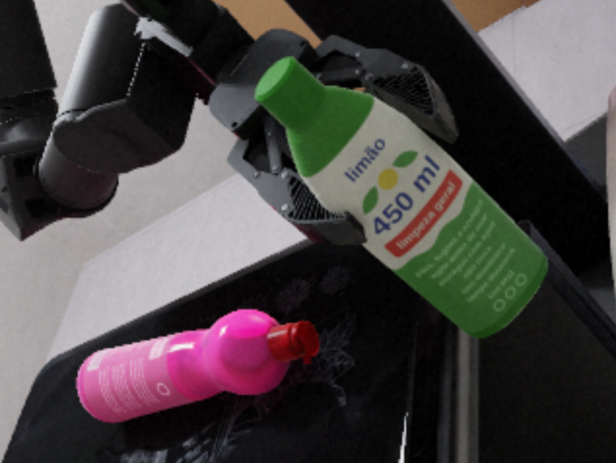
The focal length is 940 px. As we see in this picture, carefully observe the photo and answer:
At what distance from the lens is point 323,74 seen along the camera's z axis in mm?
600

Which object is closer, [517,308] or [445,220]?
[445,220]

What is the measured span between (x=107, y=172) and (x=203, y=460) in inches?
9.84

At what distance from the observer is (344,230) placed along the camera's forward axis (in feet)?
1.78

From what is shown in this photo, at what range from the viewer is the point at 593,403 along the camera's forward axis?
2.892 feet

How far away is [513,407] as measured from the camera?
2.444ft

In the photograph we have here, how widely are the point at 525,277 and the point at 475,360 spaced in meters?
0.15

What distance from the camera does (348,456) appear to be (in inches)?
26.06

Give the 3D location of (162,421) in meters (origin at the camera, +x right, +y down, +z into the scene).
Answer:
(-0.133, 0.173, 0.843)

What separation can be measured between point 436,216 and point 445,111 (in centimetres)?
6.0

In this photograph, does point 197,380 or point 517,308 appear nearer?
point 517,308

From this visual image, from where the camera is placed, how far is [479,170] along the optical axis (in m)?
1.38

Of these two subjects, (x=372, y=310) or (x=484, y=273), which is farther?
(x=372, y=310)

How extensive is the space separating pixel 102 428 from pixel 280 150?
436mm

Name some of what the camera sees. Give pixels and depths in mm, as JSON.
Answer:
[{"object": "pink bottle", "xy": [259, 351], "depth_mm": 727}]

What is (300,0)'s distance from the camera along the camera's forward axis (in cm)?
121.1

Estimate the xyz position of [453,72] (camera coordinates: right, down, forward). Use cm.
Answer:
(19.3, -21.1, 129.0)

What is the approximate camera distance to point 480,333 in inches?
23.32
